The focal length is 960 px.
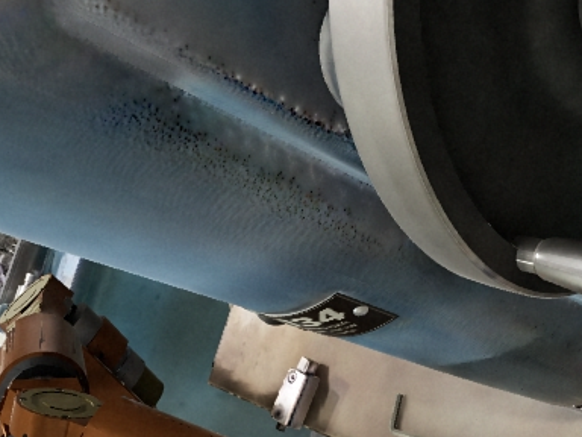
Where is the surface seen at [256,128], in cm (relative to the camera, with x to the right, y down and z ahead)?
(-0.9, -2.5, 26.8)

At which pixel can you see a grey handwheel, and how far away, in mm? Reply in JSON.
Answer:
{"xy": [572, 46], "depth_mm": 242}

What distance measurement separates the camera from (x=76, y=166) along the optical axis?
9.56 inches

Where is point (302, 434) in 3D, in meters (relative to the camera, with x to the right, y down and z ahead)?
(0.019, 0.336, 1.505)

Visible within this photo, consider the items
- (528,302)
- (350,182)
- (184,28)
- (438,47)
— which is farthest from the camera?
(528,302)

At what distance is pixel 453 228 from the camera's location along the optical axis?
22.4 centimetres

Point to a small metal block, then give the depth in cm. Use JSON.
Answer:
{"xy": [297, 402], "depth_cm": 69.6}

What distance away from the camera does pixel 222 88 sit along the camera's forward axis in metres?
0.251

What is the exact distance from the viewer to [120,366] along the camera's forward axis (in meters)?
0.829

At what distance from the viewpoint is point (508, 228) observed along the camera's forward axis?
24.9 cm

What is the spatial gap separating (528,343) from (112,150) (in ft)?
0.690

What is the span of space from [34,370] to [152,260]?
0.368 meters

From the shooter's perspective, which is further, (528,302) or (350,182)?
(528,302)

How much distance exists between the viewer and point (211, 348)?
4.488ft

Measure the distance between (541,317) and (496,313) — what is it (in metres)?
0.029

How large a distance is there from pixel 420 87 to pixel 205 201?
8.1 cm

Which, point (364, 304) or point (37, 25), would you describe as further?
point (364, 304)

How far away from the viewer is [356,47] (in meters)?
0.209

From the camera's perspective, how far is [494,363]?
38.9 centimetres
